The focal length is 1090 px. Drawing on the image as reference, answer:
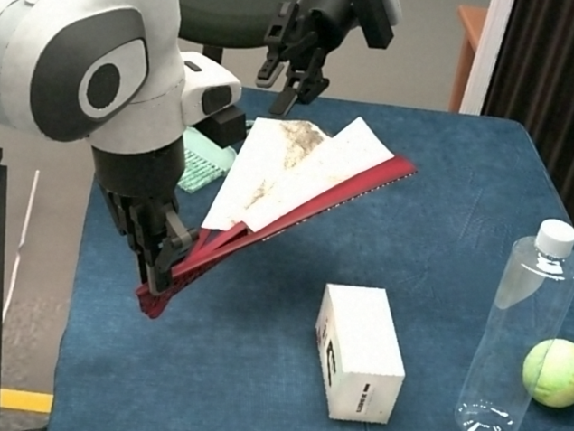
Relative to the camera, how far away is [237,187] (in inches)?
44.26

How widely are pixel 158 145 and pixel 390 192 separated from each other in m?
0.58

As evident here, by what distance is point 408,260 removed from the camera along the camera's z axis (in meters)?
1.26

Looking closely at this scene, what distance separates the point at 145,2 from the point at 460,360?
0.54 meters

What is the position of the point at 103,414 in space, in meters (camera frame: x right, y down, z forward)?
(-0.164, 0.178, 0.972)

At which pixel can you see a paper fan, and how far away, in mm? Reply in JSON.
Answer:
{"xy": [290, 168], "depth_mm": 1143}

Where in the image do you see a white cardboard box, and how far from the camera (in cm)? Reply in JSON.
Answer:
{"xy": [366, 354], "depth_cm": 100.9}

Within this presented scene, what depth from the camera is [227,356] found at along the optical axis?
3.498 ft

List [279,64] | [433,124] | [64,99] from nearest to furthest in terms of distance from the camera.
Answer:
1. [64,99]
2. [279,64]
3. [433,124]

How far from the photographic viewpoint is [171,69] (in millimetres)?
821

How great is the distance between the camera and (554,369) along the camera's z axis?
1.05 m

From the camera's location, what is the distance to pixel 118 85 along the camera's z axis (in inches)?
29.35

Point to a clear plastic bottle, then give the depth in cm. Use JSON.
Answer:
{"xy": [540, 315], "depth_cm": 93.2}

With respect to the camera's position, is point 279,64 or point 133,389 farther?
point 279,64

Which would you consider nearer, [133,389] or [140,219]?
[140,219]

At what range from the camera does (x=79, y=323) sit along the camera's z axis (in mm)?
1068

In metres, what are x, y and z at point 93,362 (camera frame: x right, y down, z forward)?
(-0.183, 0.139, 1.025)

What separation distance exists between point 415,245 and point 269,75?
26.3cm

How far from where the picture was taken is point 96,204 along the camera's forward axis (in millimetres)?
1242

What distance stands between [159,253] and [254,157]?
255 millimetres
